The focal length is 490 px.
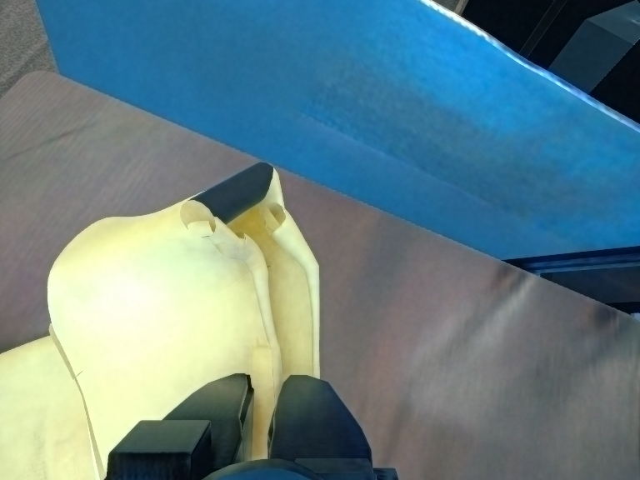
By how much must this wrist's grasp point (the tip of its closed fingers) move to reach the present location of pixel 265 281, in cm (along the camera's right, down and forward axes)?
(-0.2, -3.4, 0.5)

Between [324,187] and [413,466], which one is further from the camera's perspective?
[324,187]

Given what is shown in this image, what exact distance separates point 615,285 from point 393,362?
19.6cm

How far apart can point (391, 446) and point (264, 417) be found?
166mm

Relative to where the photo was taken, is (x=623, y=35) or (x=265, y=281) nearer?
(x=265, y=281)

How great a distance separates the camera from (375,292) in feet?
0.954

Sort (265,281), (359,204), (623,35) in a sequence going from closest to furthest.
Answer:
1. (265,281)
2. (359,204)
3. (623,35)

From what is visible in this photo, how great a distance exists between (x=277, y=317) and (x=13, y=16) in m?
1.511

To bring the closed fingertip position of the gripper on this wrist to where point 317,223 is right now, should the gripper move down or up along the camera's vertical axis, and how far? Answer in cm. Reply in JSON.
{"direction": "up", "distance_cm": 5.5}

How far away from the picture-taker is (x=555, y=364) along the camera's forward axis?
29.0 centimetres

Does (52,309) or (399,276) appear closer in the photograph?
(52,309)

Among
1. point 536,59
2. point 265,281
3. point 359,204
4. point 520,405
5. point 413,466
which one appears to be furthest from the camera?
point 536,59

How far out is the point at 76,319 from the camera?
0.141 meters

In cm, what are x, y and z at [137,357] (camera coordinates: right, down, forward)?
(-5.0, 3.2, 13.7)

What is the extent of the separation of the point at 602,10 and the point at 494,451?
48.08 inches

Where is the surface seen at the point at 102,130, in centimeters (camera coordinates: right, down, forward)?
(-13.6, -6.8, 30.9)

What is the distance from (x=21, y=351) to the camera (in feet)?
0.720

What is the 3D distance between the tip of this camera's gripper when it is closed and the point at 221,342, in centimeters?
2.4

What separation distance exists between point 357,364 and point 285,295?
147mm

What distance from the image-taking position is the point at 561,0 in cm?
70.7

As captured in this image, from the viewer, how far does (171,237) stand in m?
0.124

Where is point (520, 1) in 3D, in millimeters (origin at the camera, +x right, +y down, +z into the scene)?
(521, -621, 1285)

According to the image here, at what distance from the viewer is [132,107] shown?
1.050 feet

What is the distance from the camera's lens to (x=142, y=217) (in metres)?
0.139

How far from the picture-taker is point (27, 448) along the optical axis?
0.210m

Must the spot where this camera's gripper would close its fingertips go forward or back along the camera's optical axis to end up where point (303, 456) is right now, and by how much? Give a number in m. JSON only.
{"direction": "back", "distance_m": 0.042}

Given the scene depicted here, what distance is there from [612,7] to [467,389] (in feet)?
3.912
